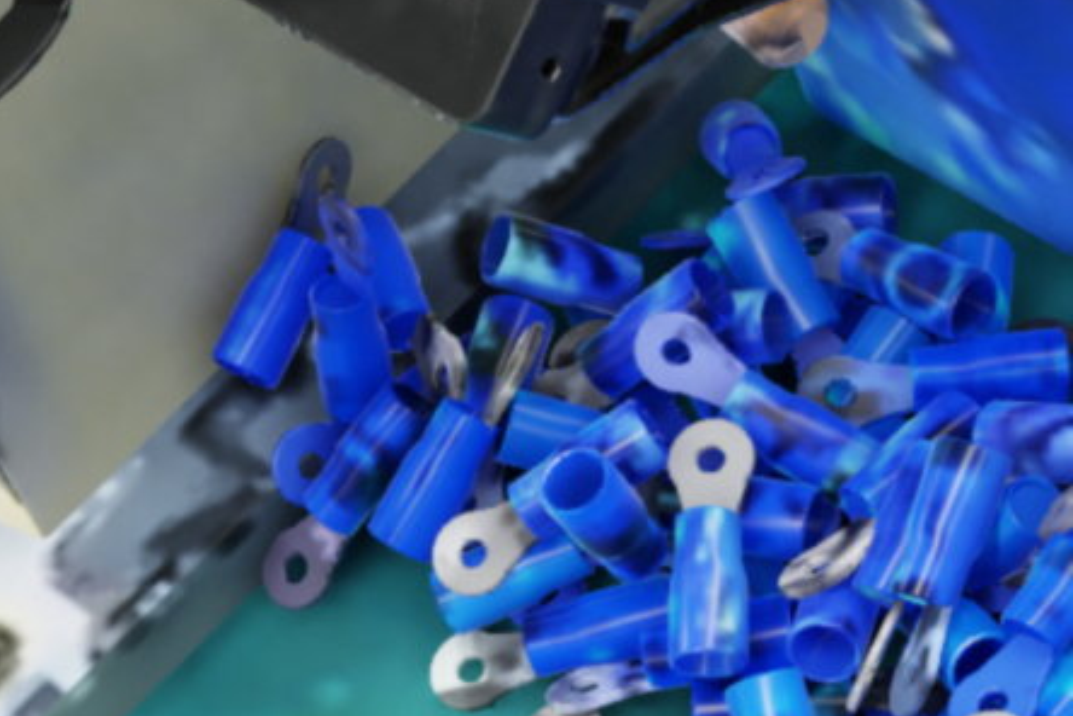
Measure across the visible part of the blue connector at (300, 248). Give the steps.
Actual span ~ 4.2 cm
Opposite edges: (241, 377), (347, 149)
Apparent span = sqrt((347 - 241)**2 + (377 - 149)**2) = 251 px
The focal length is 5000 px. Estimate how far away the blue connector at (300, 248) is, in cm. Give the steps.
Depth = focal length * actual span / apparent span = 5000 * 4.2 / 251 = 83.7 cm
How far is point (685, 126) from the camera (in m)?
0.86
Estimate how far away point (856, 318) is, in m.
0.83
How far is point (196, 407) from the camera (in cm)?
84.7
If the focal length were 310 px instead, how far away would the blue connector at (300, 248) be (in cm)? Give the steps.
Depth = focal length * actual span / apparent span = 310 * 4.2 / 251 = 5.2 cm
